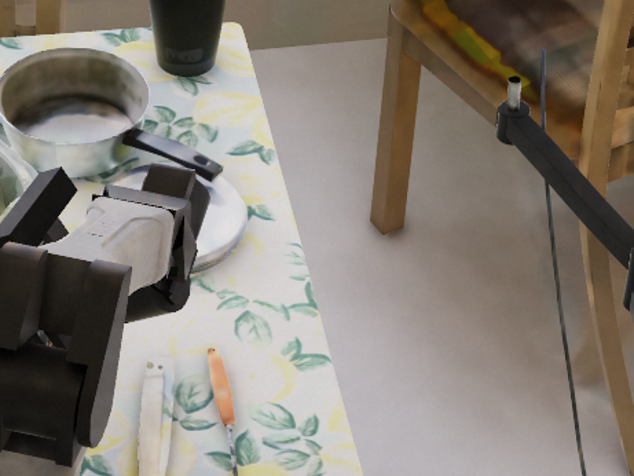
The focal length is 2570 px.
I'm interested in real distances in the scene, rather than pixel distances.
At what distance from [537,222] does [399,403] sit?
446mm

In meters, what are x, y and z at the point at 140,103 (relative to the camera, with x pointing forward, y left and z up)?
(2.712, 0.186, 0.142)

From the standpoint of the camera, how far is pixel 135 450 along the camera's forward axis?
2380 mm

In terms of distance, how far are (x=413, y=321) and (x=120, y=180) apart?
1083mm

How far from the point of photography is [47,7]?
3.023 metres

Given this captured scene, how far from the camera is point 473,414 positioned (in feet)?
11.505

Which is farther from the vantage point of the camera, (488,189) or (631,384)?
(488,189)

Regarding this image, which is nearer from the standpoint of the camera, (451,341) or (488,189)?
(451,341)

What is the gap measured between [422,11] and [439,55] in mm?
66

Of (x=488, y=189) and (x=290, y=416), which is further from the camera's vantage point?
(x=488, y=189)

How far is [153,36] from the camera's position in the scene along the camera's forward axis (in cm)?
279.0

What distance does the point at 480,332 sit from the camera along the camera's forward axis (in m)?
3.631

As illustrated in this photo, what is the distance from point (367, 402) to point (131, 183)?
3.180ft

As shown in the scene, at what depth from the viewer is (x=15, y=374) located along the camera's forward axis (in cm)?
173.6

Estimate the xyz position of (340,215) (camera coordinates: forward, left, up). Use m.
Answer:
(3.804, -0.035, 0.034)

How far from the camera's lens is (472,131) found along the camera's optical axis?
3.970 meters

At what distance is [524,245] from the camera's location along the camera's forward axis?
377.5 cm
